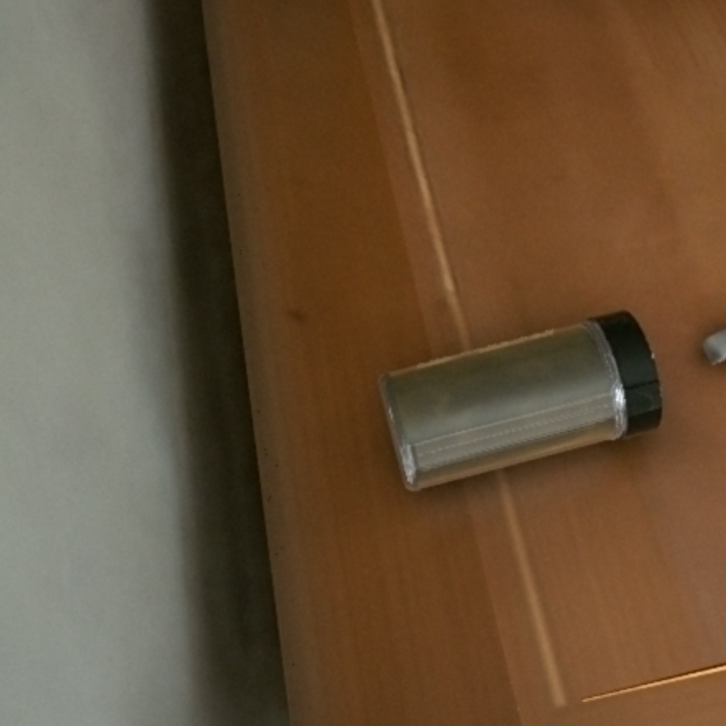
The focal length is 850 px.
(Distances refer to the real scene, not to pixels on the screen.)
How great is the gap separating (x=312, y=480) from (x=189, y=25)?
427mm

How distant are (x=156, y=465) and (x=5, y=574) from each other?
123 millimetres

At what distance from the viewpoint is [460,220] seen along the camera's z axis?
0.365 metres

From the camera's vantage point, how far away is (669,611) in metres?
0.277

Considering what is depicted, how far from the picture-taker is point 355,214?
374 mm

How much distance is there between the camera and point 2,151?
0.240 meters

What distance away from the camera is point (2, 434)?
20.2cm

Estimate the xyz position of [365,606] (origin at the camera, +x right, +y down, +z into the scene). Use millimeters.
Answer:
(1, 85, 293)

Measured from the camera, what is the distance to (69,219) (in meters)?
0.280

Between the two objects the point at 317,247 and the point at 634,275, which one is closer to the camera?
the point at 634,275

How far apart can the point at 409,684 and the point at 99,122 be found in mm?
239

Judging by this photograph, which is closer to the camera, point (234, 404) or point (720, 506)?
point (720, 506)

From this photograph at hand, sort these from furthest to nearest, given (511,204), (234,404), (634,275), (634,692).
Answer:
(234,404) → (511,204) → (634,275) → (634,692)

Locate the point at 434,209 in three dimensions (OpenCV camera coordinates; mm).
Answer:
(31, -67, 369)

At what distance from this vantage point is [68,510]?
0.228 metres

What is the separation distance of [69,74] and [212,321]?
174mm

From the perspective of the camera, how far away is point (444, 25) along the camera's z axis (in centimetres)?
42.2

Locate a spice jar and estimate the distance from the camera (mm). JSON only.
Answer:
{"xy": [506, 418], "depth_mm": 276}
